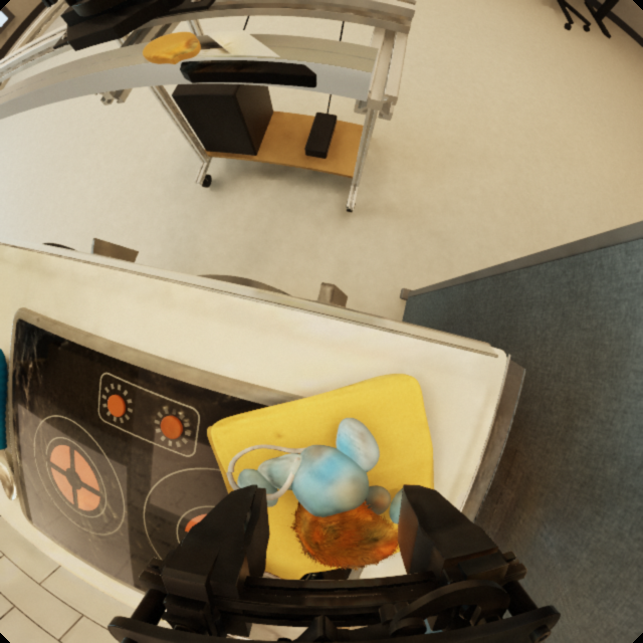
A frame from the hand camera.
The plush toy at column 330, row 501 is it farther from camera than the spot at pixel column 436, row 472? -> no
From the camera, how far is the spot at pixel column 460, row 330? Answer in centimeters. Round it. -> 49 cm
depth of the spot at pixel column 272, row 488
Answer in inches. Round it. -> 5 in
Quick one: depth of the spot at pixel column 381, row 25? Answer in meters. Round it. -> 0.12 m
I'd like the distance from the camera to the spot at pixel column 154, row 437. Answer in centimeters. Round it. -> 14 cm
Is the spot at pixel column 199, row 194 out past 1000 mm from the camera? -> no
